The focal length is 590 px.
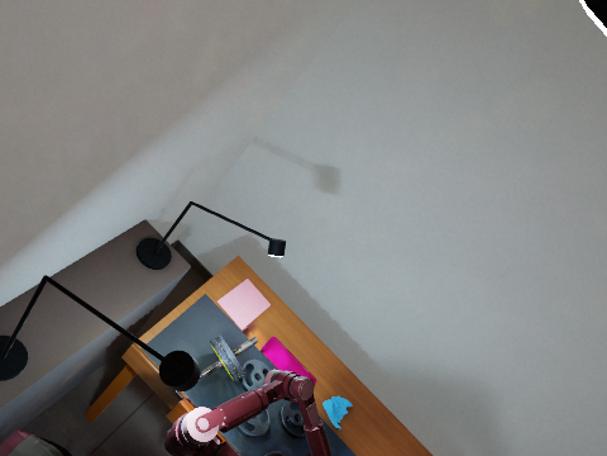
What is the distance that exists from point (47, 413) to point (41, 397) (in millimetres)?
411

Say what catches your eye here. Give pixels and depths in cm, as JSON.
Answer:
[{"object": "black lamp", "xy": [159, 252], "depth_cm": 231.7}, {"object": "pale pink square sheet", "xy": [239, 307], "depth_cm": 237.3}, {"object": "light blue cloth", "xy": [339, 405], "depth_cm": 236.0}, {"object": "low stool", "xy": [17, 437], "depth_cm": 195.5}]

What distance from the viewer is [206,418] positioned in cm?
144.8

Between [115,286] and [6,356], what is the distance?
1.499 ft

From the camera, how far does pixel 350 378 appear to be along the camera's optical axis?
2.500 metres

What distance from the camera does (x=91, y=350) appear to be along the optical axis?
2.134m

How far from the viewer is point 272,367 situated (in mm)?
2295

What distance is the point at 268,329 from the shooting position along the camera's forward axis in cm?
239.8

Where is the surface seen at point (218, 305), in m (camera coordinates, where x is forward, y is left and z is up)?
(2.323, 0.335, -0.305)

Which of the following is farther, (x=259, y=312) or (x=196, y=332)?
(x=259, y=312)

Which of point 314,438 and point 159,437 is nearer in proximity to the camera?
point 314,438

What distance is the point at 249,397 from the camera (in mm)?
1667

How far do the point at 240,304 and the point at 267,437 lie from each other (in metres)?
0.533

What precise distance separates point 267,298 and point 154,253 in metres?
0.508

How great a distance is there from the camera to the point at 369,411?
8.046ft

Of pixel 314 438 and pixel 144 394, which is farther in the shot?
pixel 144 394

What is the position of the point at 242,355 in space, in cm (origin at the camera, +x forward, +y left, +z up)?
(224.9, 23.3, -48.3)

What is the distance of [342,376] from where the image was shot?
8.122 feet
